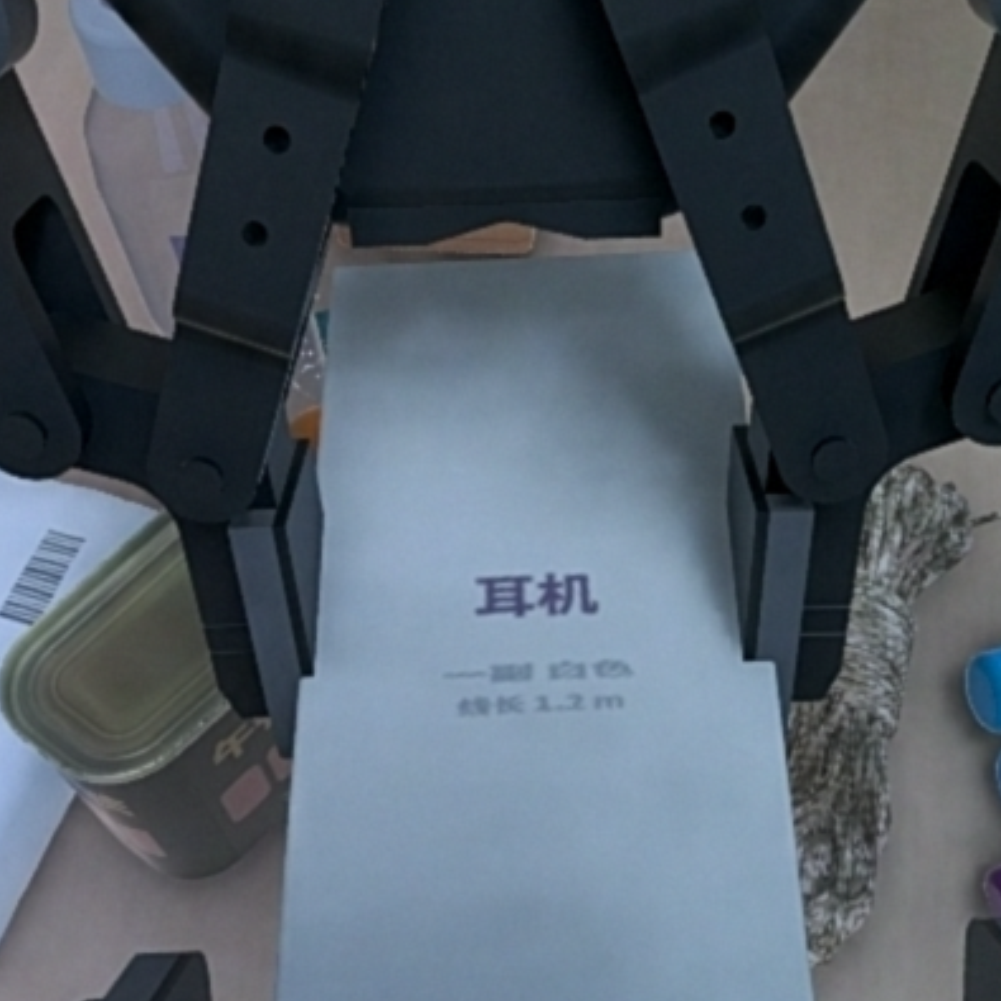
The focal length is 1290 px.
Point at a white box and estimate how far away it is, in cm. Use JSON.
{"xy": [548, 487], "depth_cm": 17.3}
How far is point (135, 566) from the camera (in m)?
0.35
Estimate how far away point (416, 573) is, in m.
0.17
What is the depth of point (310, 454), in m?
0.16
